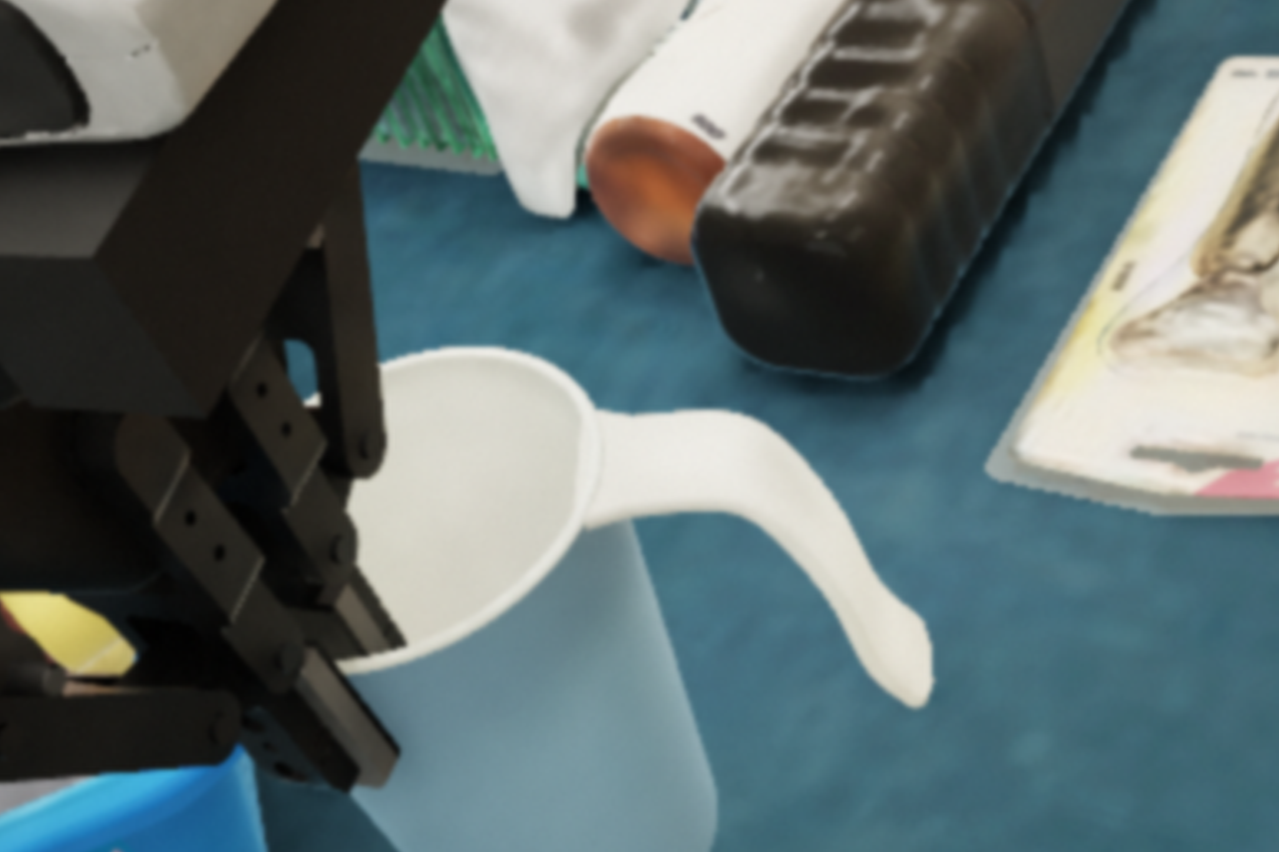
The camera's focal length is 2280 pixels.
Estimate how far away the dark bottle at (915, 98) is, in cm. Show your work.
Actual size: about 7.6 cm
Edges: (816, 39), (1027, 166)
Size in the image = sqrt((1027 - 816)^2 + (166 - 39)^2) = 246 px
Distance from the camera = focal length * actual size / size in the image = 2280 * 7.6 / 246 = 70.4 cm
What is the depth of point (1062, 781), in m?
0.555
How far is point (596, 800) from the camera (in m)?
0.426
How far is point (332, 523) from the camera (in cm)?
37.8
